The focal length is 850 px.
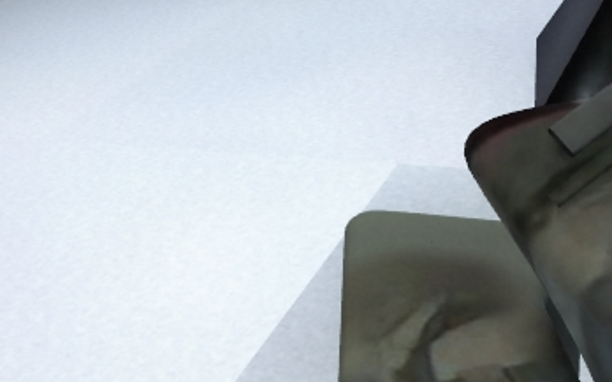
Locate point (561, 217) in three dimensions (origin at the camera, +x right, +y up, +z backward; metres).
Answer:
(0.132, -0.014, -0.445)

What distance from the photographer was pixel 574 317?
1.537 feet

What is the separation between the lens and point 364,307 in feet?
2.043

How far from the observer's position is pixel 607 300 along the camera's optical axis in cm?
42.2

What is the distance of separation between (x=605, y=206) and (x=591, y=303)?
49 mm

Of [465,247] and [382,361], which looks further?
[465,247]

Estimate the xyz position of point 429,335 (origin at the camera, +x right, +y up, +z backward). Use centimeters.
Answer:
(8.5, -9.9, -58.3)

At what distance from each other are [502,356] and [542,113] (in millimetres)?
161

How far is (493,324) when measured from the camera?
0.583m

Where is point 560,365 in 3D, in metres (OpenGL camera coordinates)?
(0.160, -0.110, -0.539)

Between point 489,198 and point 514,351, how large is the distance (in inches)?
4.49

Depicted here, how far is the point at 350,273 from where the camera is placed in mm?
666

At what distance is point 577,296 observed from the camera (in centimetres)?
44.7

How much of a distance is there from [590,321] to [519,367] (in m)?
0.105

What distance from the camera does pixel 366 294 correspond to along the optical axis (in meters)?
0.636

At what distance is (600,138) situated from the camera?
461mm

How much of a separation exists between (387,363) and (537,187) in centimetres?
16.9

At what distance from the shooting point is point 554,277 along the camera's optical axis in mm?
463

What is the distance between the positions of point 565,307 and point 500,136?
10.3 cm
